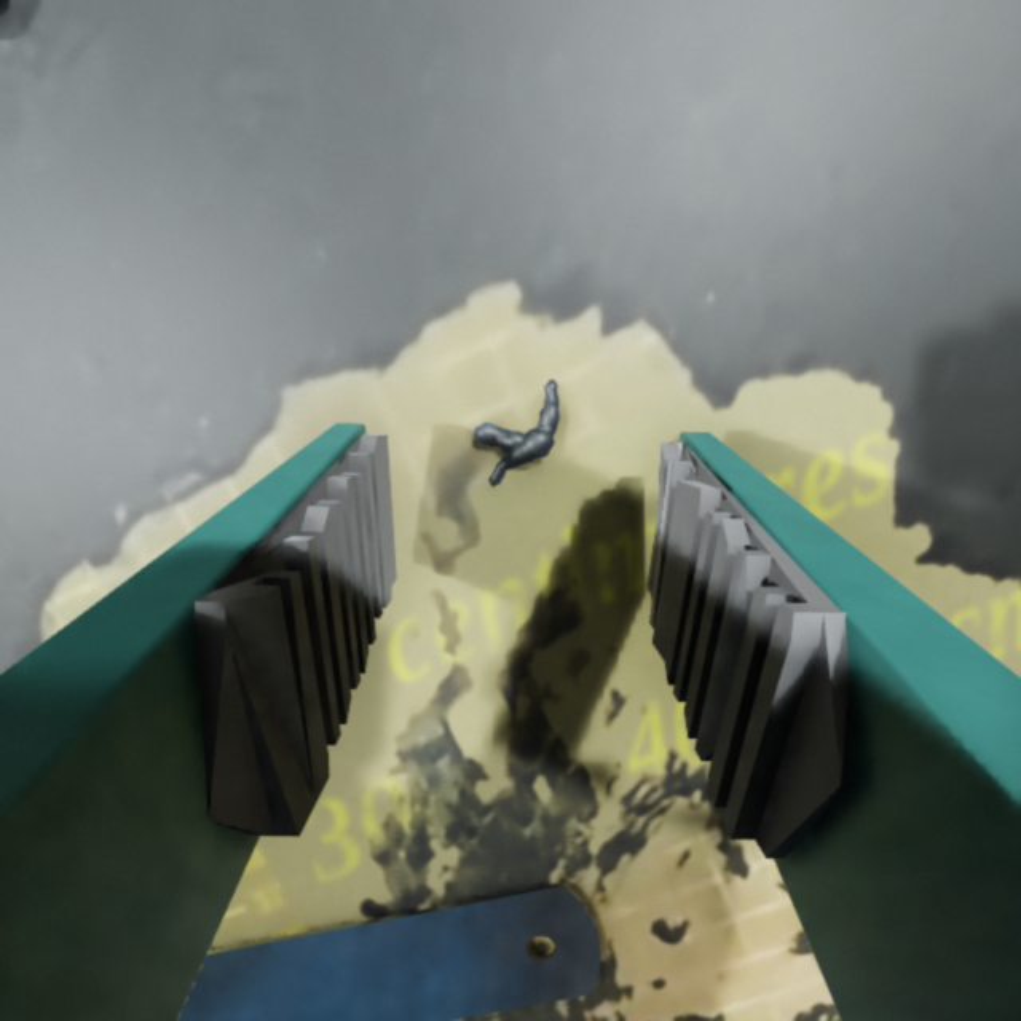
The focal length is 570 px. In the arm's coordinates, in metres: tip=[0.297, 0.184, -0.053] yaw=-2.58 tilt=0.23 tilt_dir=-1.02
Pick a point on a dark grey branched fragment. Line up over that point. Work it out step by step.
Dark grey branched fragment: at (520, 452)
Spot straight below the gripper: (519, 495)
Offset right in the picture ≈ 0.000 m
Offset up in the picture ≈ 0.007 m
Picture right, in the arm's axes = (cos(yaw), sin(yaw)) = (cos(-2.58), sin(-2.58)) = (-0.846, -0.533)
Picture up, in the arm's axes = (-sin(yaw), cos(yaw)) = (0.533, -0.846)
Move = offset right × picture right + offset up × picture up = 0.000 × (-0.846, -0.533) + 0.007 × (0.533, -0.846) = (0.004, -0.006) m
Goal = tip + move = (0.297, 0.184) + (0.004, -0.006) = (0.301, 0.178) m
Length of the move = √(0.004² + (-0.006)²) = 0.007 m
Lined up to begin with (within 0.02 m)? 0.007 < 0.02, so yes
